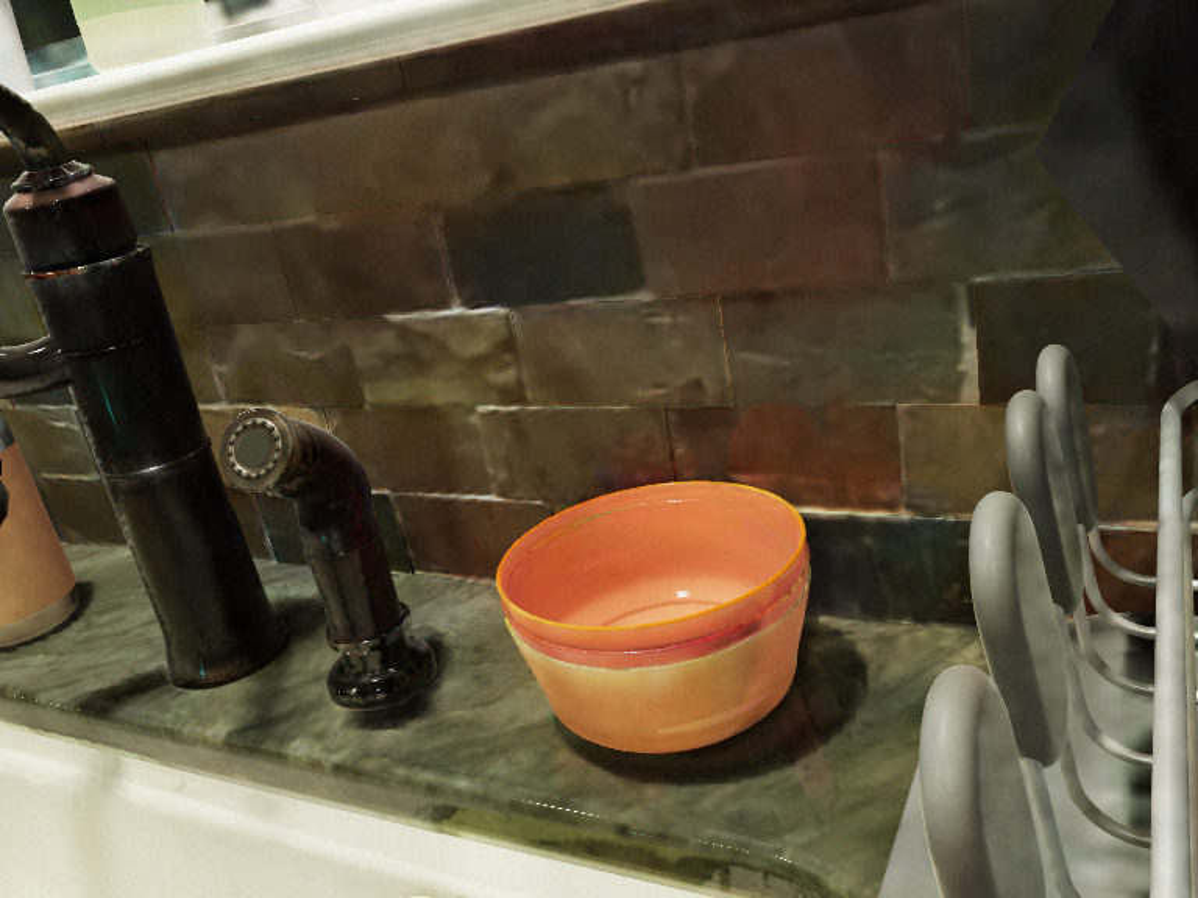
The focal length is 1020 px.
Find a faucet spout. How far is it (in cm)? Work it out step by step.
Location: (24, 360)
Endpoints: (25, 344), (37, 394)
Apparent size = sqrt((37 - 25)^2 + (394 - 344)^2) = 51 px
Actual size: about 2.1 cm
Distance from the camera = focal length * actual size / apparent size = 1020 * 2.1 / 51 = 42.0 cm
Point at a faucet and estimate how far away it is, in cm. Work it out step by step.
Location: (92, 317)
Endpoints: (87, 265), (239, 679)
Apparent size = sqrt((239 - 87)^2 + (679 - 265)^2) = 441 px
Actual size: about 19.8 cm
Distance from the camera = focal length * actual size / apparent size = 1020 * 19.8 / 441 = 45.8 cm
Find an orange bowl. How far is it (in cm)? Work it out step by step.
Location: (721, 566)
Endpoints: (502, 597), (804, 536)
Apparent size = sqrt((804 - 502)^2 + (597 - 536)^2) = 308 px
Actual size: about 12.0 cm
Distance from the camera = focal length * actual size / apparent size = 1020 * 12.0 / 308 = 39.7 cm
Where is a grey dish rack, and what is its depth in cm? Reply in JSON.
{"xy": [977, 831], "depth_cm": 14.6}
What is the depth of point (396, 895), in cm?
40.5
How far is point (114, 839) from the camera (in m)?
0.50
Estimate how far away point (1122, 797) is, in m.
0.28
